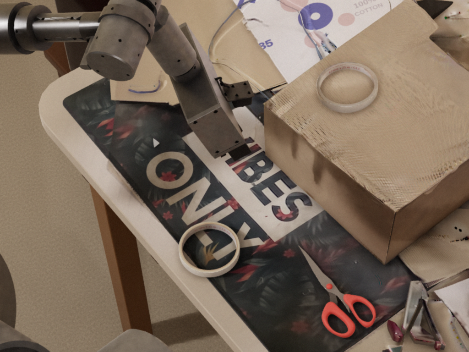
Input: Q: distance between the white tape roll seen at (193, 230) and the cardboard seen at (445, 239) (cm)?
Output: 35 cm.
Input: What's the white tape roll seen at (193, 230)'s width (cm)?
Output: 8 cm.
